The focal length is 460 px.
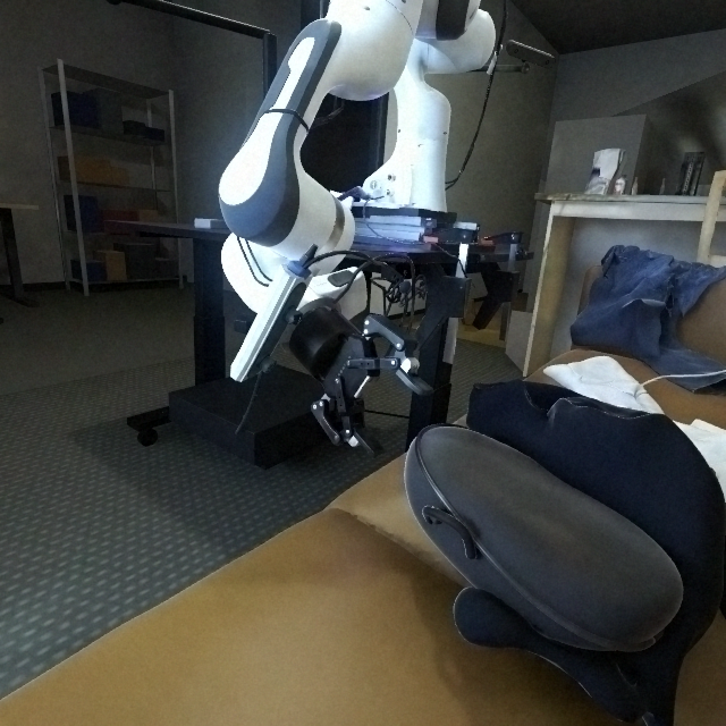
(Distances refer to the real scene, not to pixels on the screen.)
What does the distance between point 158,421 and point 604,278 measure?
1.45 m

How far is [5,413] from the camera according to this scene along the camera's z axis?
168.7 cm

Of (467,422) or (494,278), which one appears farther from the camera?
(494,278)

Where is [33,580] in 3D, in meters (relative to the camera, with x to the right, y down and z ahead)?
(-0.681, 0.449, 0.949)

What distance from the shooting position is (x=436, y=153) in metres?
0.96

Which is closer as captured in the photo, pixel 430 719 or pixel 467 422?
pixel 430 719

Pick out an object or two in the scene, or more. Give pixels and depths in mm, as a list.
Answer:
- dark hard case (470, 503): 348 mm
- blue denim garment (622, 296): 1298 mm

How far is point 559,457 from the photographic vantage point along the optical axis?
449mm

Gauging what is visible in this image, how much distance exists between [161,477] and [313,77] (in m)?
1.20

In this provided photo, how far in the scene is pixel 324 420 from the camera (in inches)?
20.68

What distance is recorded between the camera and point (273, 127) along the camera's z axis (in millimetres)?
475

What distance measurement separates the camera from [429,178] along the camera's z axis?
3.169ft

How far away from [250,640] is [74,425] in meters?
1.60

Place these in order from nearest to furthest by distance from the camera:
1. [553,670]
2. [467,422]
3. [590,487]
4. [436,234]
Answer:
[553,670], [590,487], [467,422], [436,234]

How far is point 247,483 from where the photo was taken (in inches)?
52.69

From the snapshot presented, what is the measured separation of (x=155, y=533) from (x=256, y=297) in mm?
826

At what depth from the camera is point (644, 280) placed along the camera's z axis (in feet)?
4.09

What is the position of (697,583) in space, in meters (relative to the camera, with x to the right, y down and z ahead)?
(0.265, 0.175, 0.364)
